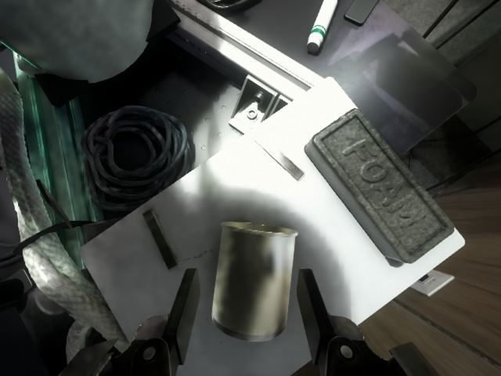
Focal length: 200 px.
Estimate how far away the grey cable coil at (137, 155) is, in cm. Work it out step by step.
Physical span ≈ 12.6 cm
Edge pixels: (84, 167), (190, 145)
Span in the image = √((190 - 84)² + (167 - 145)²) = 108 px
Depth = focal length × physical span / span in the image = 200 × 12.6 / 108 = 23.3 cm
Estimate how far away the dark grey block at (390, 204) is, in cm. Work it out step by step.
Physical span ≈ 12.5 cm
Edge pixels: (328, 124), (427, 252)
Span in the image = √((427 - 328)² + (252 - 124)²) = 162 px
Depth = focal length × physical span / span in the image = 200 × 12.5 / 162 = 15.4 cm
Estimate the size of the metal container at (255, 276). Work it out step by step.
Physical span ≈ 8.8 cm
Edge pixels: (245, 340), (260, 224)
Span in the image = √((260 - 245)² + (340 - 224)²) = 117 px
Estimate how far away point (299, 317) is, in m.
0.182
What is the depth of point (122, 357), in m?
0.078
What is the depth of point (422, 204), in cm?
16.3
